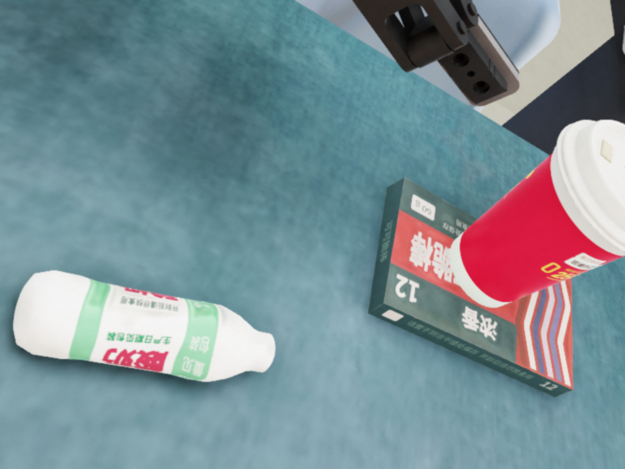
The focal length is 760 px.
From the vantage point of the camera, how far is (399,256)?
1.561ft

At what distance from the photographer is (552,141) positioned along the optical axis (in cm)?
88.6

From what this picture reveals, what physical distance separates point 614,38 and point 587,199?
54.7 cm

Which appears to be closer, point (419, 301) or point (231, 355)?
point (231, 355)

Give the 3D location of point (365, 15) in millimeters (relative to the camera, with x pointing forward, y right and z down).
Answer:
(265, 19, -76)

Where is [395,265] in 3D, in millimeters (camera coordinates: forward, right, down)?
(470, 51, 19)

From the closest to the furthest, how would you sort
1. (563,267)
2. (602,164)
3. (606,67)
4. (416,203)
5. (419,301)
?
(602,164)
(563,267)
(419,301)
(416,203)
(606,67)

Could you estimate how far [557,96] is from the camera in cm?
91.8

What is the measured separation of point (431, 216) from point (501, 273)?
6.9 centimetres

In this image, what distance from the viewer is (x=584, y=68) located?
2.925 ft

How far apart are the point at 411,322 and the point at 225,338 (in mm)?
144

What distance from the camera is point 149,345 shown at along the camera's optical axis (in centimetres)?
34.5

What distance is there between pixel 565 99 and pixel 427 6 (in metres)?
0.695

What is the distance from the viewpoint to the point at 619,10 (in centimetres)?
85.2

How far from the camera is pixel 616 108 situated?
80.7cm

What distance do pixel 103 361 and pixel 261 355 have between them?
0.253 ft

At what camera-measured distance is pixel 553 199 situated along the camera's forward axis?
418 mm

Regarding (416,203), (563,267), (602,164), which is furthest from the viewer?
(416,203)

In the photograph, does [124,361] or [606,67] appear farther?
[606,67]

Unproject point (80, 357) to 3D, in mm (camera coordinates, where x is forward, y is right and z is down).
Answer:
(338, -103, 55)

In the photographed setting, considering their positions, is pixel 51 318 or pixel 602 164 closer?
pixel 51 318

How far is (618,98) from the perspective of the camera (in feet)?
2.664

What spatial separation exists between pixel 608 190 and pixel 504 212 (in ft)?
0.238
